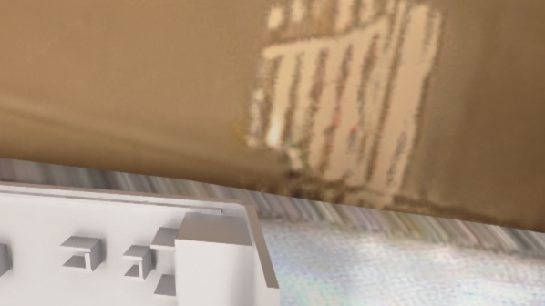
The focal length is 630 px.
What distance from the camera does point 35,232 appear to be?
18.0 cm

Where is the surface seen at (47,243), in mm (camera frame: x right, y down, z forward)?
(-63, 25, 180)

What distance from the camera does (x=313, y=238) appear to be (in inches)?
7.13

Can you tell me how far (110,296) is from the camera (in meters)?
0.181

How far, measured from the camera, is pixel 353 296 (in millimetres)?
185

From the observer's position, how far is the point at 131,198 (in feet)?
0.559

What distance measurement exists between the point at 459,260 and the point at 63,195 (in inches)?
4.31

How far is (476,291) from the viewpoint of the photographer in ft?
0.575

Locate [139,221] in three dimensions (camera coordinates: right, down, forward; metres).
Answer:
(-0.036, 0.018, 0.172)

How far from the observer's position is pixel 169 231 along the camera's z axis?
168 millimetres

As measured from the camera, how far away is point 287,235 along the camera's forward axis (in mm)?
182

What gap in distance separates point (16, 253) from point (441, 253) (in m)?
0.120

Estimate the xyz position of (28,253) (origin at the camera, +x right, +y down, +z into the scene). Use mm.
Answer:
(-70, 29, 183)

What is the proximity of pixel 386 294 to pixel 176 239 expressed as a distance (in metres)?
0.066

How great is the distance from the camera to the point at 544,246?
0.171m

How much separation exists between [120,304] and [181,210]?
37 millimetres
